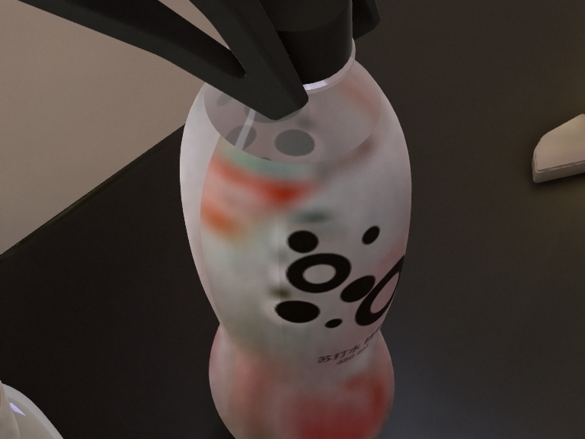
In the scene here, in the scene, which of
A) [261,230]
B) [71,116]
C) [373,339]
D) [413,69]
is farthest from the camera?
[71,116]

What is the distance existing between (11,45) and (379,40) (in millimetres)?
1199

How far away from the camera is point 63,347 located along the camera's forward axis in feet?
1.594

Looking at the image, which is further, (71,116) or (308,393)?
(71,116)

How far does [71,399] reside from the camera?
1.543 feet

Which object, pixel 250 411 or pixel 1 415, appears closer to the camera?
pixel 1 415

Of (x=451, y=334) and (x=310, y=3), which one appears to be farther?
(x=451, y=334)

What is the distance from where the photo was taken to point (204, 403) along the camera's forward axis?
46.8cm

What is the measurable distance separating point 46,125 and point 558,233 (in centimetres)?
117.6

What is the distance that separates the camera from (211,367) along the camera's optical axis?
1.384 feet

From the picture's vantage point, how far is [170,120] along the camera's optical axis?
63.02 inches

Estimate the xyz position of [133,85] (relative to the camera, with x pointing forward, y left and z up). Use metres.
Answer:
(1.643, 0.220, 0.185)

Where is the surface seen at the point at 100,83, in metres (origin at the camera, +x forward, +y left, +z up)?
(1.647, 0.267, 0.189)

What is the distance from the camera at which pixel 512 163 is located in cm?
54.4

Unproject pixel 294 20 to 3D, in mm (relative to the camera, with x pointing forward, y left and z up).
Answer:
(284, 0, 47)

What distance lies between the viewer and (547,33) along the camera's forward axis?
0.599 meters

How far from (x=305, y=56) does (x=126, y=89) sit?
137.9 centimetres

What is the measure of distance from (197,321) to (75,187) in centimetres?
106.7

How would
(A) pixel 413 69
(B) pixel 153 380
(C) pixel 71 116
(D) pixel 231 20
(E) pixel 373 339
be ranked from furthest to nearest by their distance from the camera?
(C) pixel 71 116
(A) pixel 413 69
(B) pixel 153 380
(E) pixel 373 339
(D) pixel 231 20

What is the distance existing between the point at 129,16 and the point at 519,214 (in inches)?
10.99

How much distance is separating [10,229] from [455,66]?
1.004 meters

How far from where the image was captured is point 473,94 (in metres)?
0.573

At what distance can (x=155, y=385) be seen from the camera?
47.4cm
